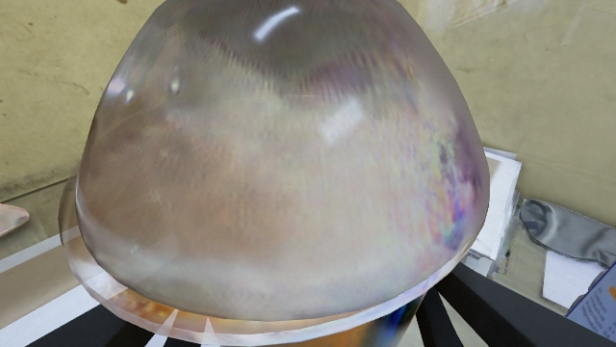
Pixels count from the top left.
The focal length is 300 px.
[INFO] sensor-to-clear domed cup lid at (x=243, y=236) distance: 4 cm
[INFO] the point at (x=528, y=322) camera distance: 6 cm
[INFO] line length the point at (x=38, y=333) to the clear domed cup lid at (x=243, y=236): 33 cm
